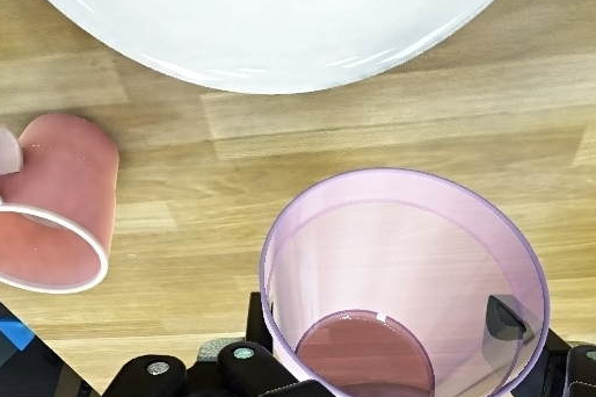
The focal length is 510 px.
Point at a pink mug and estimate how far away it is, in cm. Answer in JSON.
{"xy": [65, 199], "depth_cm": 20.7}
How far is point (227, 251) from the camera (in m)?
0.33
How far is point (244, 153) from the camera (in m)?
0.26
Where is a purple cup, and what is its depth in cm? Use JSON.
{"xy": [386, 295], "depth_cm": 20.1}
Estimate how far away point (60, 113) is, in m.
0.24
